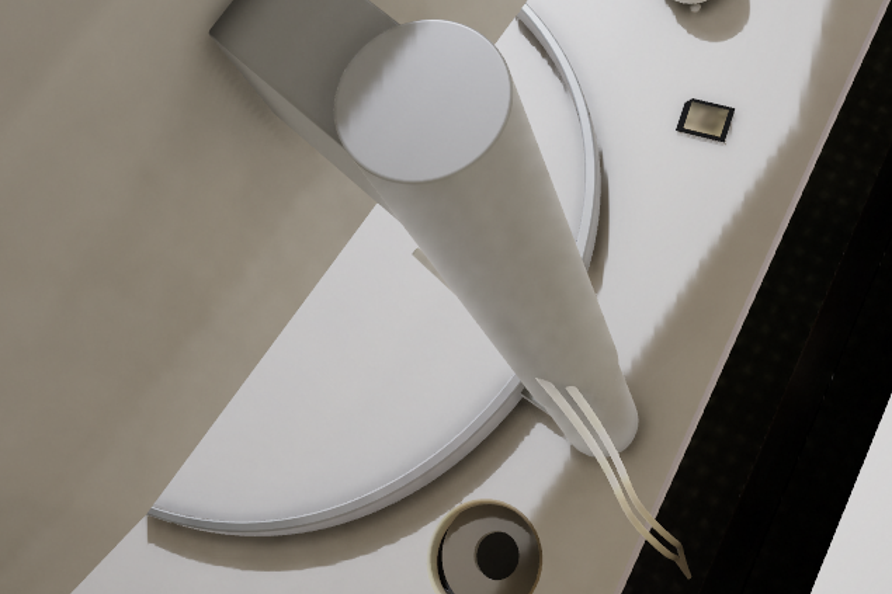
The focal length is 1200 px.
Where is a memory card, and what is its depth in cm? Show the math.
Location: (711, 117)
Opposite edges: (681, 113), (730, 125)
Size in pixels = √((730 - 681)² + (125 - 113)²) = 50 px
Physical size ≈ 3.2 cm
Distance from the camera = focal length · physical size / size in pixels = 1200 · 3.2 / 50 = 76.8 cm
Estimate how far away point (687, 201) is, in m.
0.750
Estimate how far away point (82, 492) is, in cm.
45.3
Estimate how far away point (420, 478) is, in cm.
70.4
